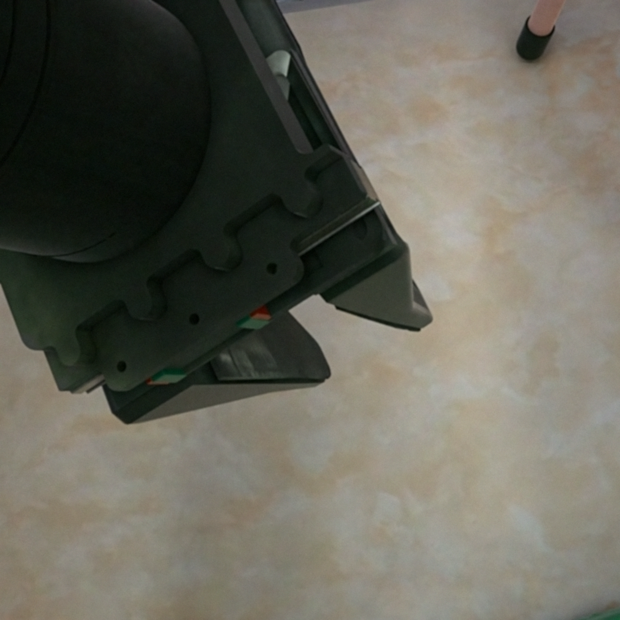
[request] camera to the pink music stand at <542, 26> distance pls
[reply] 567 millimeters
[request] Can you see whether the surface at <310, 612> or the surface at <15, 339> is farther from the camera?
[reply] The surface at <15, 339>
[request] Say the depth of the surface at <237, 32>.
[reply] 184 millimeters
